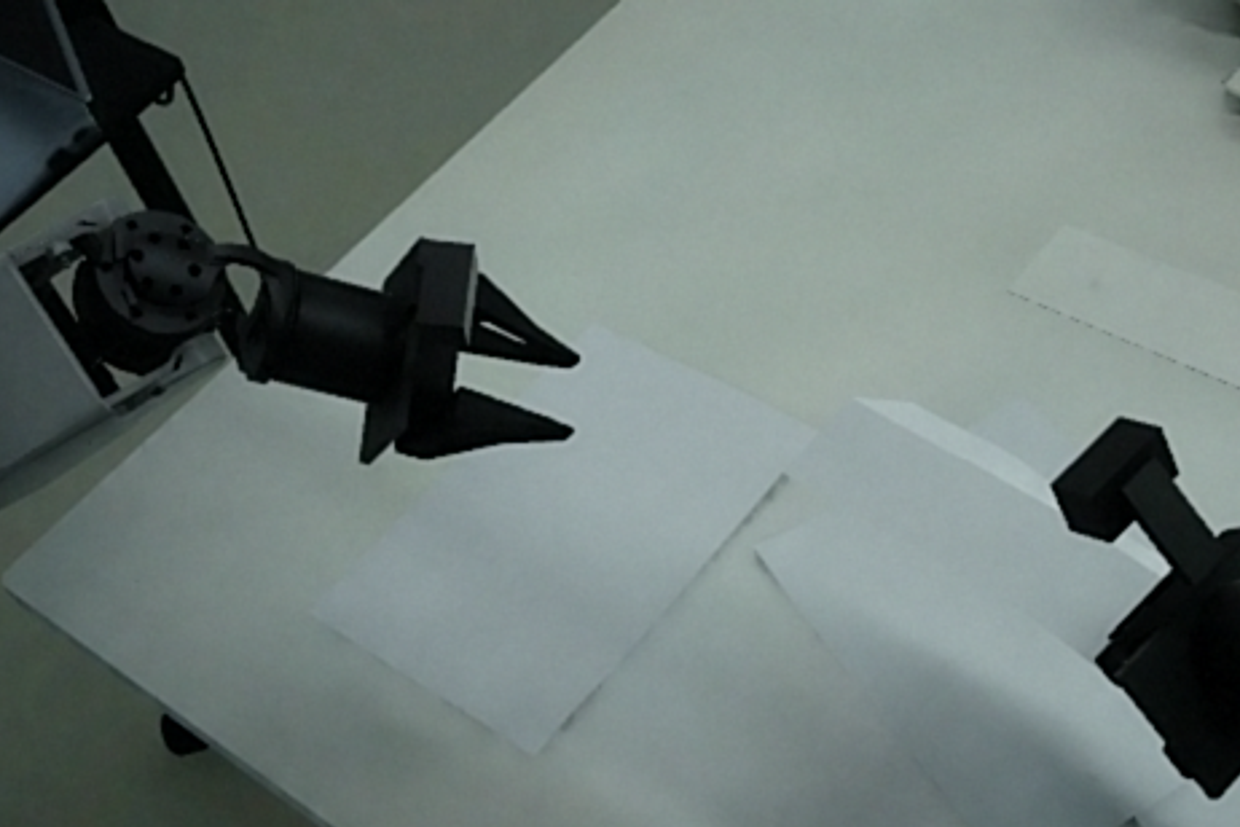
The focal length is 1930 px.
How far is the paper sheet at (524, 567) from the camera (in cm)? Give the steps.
True size: about 29.5 cm
Edges: (420, 684), (701, 373)
Size in pixels = sqrt((701 - 420)^2 + (684 - 373)^2) = 419 px
Depth = focal length * true size / size in pixels = 1930 * 29.5 / 419 = 135.9 cm
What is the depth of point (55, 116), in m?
1.386
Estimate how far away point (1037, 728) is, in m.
1.133
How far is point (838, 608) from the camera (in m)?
1.212
